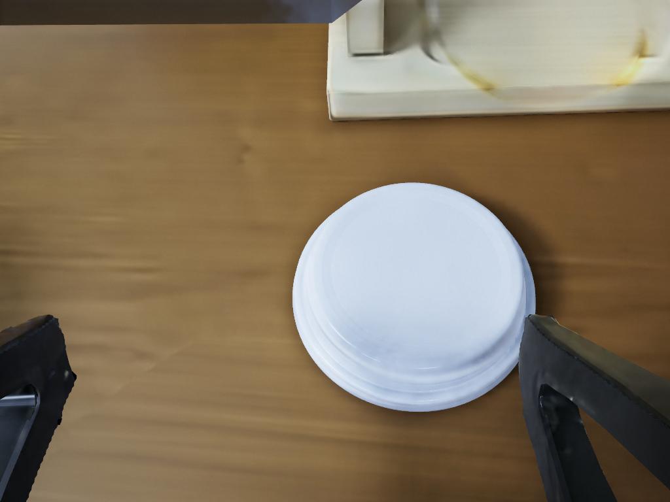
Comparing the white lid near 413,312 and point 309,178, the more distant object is point 309,178.
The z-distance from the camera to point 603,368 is 8.1 cm.
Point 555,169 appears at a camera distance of 21.2 cm.
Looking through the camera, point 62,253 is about 20.8 cm away.
